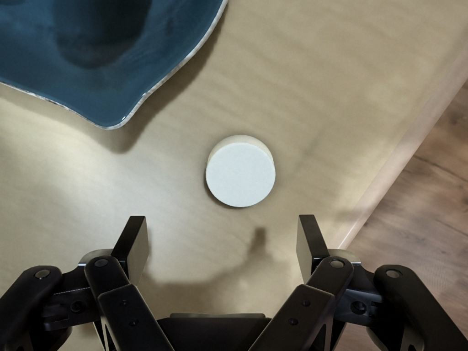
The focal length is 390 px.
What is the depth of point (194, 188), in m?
0.27
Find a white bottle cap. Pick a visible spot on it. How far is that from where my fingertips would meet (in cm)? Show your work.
Where the fingertips would meet: at (223, 225), depth ~ 19.6 cm
White bottle cap: at (241, 166), depth ~ 24.4 cm
Ahead = object depth - fingertip depth = 24.4 - 19.6 = 4.8 cm
Right of the fingertips ~ 1.0 cm
Down from the fingertips ~ -3.1 cm
Total distance = sqrt(ahead**2 + right**2 + down**2) = sqrt(4.8**2 + 1.0**2 + (-3.1)**2) = 5.8 cm
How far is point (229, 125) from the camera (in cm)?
25.2
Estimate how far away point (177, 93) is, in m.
0.24
